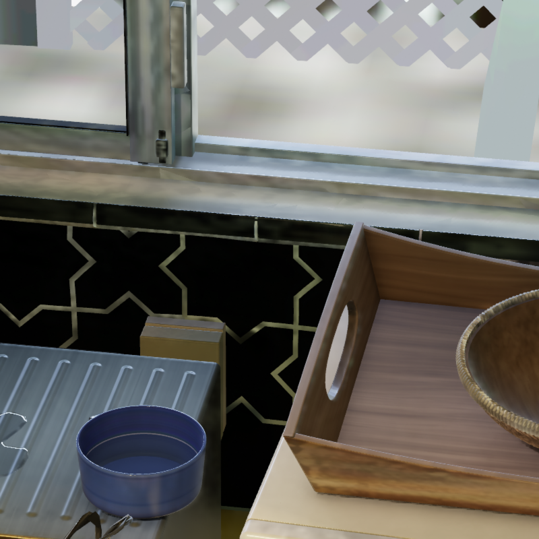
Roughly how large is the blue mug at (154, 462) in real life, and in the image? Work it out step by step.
Physical size ~ 10.2 cm
Edges: (78, 462), (204, 462)
Size in pixels = 204 - 78 = 126 px
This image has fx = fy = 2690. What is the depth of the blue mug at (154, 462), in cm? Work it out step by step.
Depth = focal length * physical size / size in pixels = 2690 * 10.2 / 126 = 217.8 cm
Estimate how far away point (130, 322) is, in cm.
258.1
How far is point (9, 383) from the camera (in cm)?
238.7
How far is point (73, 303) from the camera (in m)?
2.578
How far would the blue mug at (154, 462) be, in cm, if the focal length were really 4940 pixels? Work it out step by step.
Depth = focal length * physical size / size in pixels = 4940 * 10.2 / 126 = 399.9 cm
